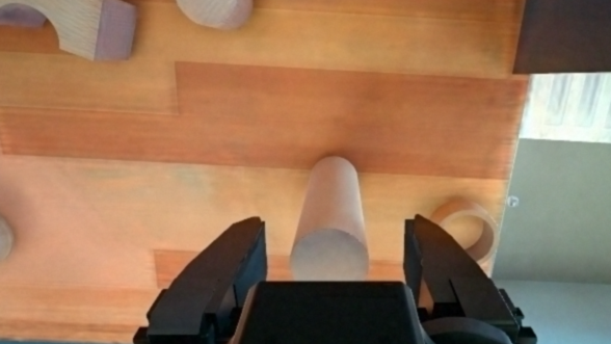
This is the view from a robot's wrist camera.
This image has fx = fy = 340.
**Question:** camera to the tall wooden cylinder seen at column 331, row 258 distance pls
**Answer:** Roughly 12.2 centimeters

**Question:** What is the distance between the camera and the spot at pixel column 84, row 140?
**Answer:** Roughly 21.6 centimeters

**Question:** Quick one: how much further out is the spot at pixel column 7, row 22 than the spot at pixel column 296, row 268?
**Answer:** Roughly 5.2 centimeters

**Question:** Please tell me the depth of the wooden ring seen at column 489, row 242 as seen from the camera.
**Answer:** Roughly 19.8 centimeters

**Question:** dist the spot at pixel column 414, row 322 to the tall wooden cylinder seen at column 331, row 258?
**Answer:** Roughly 7.1 centimeters

**Question:** Is the spot at pixel column 414, row 322 in front of the spot at pixel column 245, row 179, as seen from the camera? True or false?
**Answer:** True

**Question:** Give me the range from the camera to the spot at pixel column 413, row 122.
**Answer:** Roughly 19.2 centimeters

